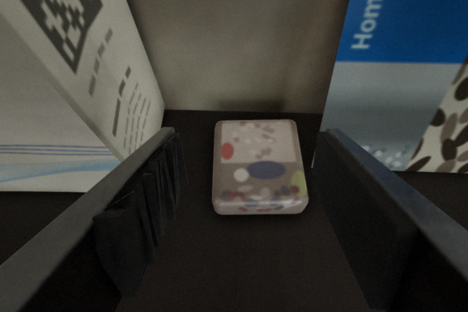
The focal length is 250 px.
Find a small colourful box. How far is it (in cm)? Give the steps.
Pixel: (244, 160)
Endpoints: (259, 120), (260, 214)
Size in pixels = √((260 − 259)² + (214 − 120)²) = 94 px
Physical size ≈ 6.0 cm
Depth = focal length × physical size ÷ size in pixels = 250 × 6.0 ÷ 94 = 16.0 cm
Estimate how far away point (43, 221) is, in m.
0.155
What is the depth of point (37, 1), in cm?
7.4
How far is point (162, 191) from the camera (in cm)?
6.5
